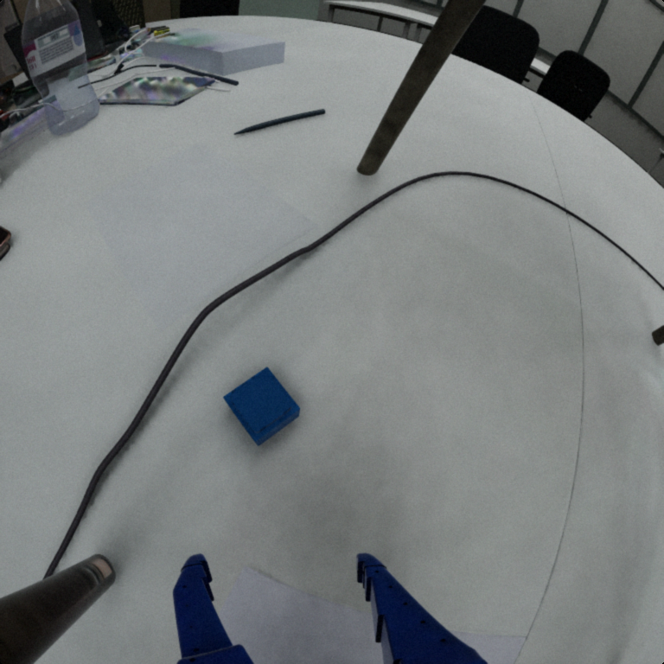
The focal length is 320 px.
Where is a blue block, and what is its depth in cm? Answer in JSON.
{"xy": [252, 399], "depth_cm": 17.1}
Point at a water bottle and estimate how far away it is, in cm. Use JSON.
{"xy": [75, 99], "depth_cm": 29.8}
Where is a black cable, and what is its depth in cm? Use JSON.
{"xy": [167, 369], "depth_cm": 17.5}
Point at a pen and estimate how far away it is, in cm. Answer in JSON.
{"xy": [317, 111], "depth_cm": 37.6}
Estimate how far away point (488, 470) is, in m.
0.189
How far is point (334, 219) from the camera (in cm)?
27.8
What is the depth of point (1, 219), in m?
0.240
